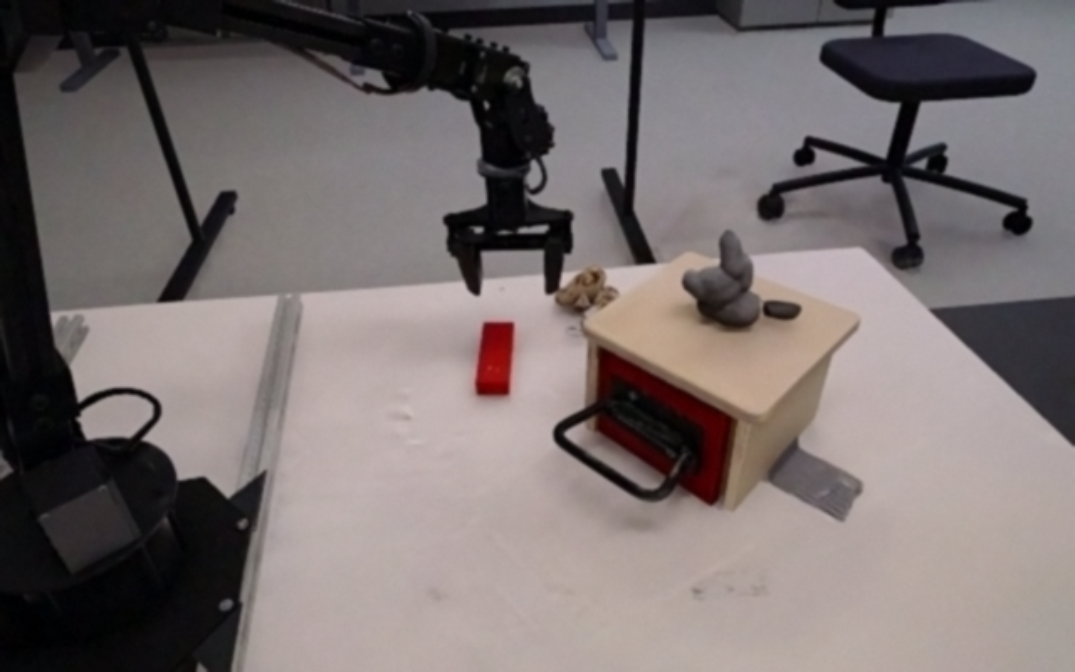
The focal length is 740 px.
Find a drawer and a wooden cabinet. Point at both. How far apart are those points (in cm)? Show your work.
Drawer: at (679, 427), depth ≈ 52.8 cm
Wooden cabinet: at (749, 380), depth ≈ 49.6 cm
Gap across the image ≈ 5.4 cm
Depth gap = 52.8 − 49.6 = 3.2 cm
Distance = √(gap across the image² + depth gap²) = √(5.4² + 3.2²) = 6.3 cm
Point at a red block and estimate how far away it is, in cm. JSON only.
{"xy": [494, 365], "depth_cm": 65.9}
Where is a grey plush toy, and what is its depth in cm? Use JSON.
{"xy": [723, 293], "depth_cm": 52.1}
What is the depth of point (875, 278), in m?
0.788
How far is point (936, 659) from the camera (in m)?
0.445
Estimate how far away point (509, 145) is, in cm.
52.4
